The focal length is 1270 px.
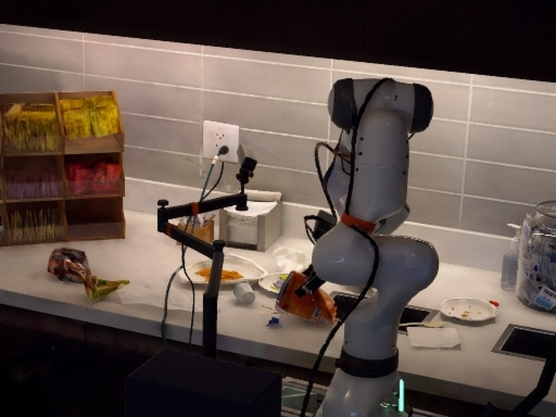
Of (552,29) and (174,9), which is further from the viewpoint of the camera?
(174,9)

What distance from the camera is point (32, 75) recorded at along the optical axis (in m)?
3.984

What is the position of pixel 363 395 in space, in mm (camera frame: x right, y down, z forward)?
(172, 378, 2566)

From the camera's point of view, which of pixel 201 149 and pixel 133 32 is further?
pixel 201 149

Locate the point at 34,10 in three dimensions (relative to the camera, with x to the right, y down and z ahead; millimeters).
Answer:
(-672, -547, 3511)

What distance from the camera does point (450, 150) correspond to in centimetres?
350.0

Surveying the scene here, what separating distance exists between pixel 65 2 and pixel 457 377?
1486mm

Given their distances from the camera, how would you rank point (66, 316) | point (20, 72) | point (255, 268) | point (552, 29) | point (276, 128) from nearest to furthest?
1. point (552, 29)
2. point (66, 316)
3. point (255, 268)
4. point (276, 128)
5. point (20, 72)

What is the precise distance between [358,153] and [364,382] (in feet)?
1.524

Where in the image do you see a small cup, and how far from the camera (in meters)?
(245,298), 3.226 meters

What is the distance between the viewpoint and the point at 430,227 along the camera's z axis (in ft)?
11.697

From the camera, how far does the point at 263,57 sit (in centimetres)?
364.8

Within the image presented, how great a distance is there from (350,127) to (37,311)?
1.095 metres

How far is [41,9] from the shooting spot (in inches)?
137.80

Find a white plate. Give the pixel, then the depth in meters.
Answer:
(483, 307), 3.249 meters

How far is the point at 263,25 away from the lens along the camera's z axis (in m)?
3.249

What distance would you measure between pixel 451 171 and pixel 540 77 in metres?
0.569

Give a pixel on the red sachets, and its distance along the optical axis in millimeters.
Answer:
[109, 167], 3604 millimeters

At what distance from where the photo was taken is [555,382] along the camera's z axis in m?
2.854

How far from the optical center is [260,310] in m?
3.206
